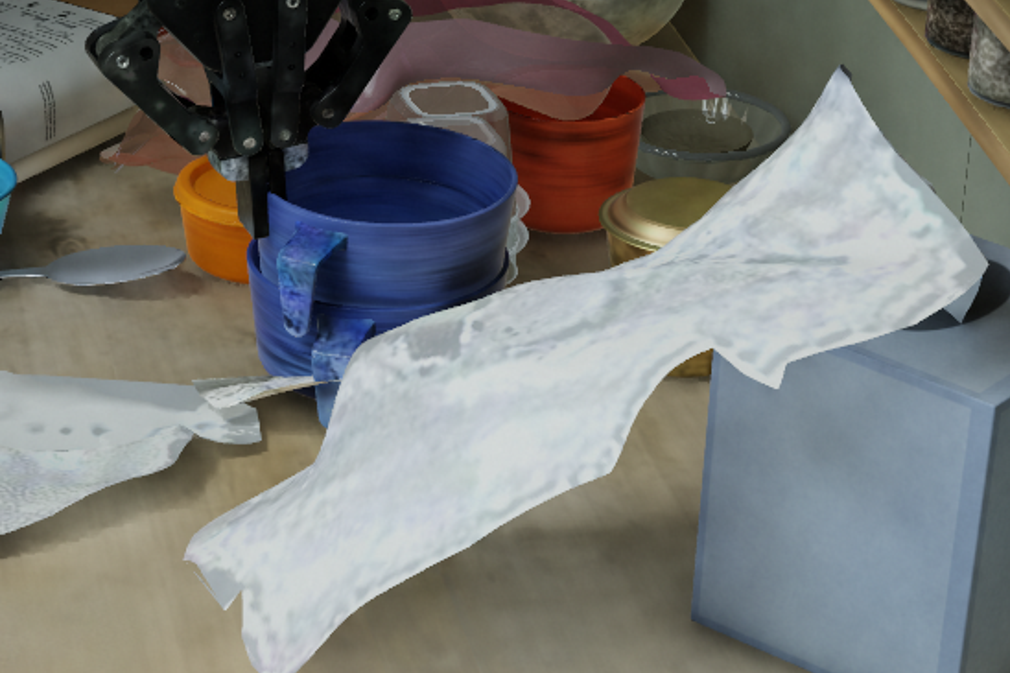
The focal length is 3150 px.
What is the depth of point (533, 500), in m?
0.996
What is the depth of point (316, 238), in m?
1.237
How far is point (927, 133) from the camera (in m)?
1.354
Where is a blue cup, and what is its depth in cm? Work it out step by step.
Pixel: (446, 209)
Opposite edges: (258, 243), (517, 179)
Apparent size = sqrt((517 - 258)^2 + (243 - 179)^2) = 267 px
True size: about 11.0 cm
Distance = focal length * true size / apparent size = 3150 * 11.0 / 267 = 129.8 cm
